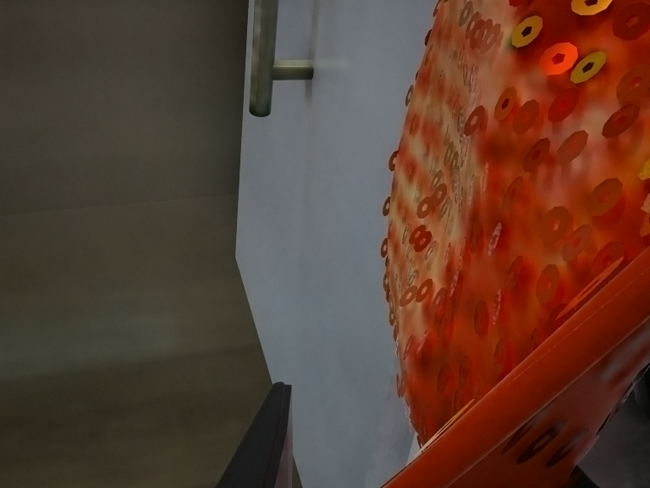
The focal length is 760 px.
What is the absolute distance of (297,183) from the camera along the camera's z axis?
364 millimetres

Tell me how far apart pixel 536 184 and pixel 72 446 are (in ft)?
2.58

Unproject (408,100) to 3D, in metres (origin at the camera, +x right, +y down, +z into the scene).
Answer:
(0.017, -0.029, 0.156)

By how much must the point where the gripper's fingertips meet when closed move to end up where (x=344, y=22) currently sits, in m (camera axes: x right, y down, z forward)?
(-0.004, -0.108, 0.165)

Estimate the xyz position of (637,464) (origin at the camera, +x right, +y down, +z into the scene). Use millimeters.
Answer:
(90, 63, 218)

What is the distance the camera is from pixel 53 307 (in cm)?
67.5

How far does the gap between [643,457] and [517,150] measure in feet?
0.53

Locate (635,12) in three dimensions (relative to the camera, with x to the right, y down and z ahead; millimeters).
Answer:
(34, -26, 84)

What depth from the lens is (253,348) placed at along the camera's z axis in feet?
2.54

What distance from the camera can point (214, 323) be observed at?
739 mm

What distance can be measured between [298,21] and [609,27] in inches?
10.61

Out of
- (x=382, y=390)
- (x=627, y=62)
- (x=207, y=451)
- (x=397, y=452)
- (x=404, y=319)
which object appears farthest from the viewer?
(x=207, y=451)

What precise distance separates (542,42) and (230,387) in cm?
73.9

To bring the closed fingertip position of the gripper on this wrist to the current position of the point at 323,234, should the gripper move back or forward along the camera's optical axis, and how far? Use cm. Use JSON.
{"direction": "forward", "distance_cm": 21.2}

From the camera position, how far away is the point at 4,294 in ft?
2.14

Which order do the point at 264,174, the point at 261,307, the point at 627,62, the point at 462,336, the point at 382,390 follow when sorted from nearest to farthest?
the point at 627,62
the point at 462,336
the point at 382,390
the point at 264,174
the point at 261,307

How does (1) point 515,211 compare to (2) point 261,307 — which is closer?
(1) point 515,211

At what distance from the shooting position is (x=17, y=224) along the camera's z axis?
61.5 centimetres

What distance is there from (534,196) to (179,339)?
0.68 meters

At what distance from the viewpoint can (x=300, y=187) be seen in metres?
0.36

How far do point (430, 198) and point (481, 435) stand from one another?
109 mm

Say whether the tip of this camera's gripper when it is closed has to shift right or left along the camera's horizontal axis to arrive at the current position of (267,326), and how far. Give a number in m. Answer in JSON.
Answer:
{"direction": "left", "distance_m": 0.045}

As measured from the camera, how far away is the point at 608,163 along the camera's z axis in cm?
8.1

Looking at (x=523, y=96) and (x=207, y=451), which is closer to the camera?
(x=523, y=96)

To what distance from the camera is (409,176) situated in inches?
6.19

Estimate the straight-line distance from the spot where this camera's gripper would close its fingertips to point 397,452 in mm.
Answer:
184

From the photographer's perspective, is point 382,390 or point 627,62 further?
point 382,390
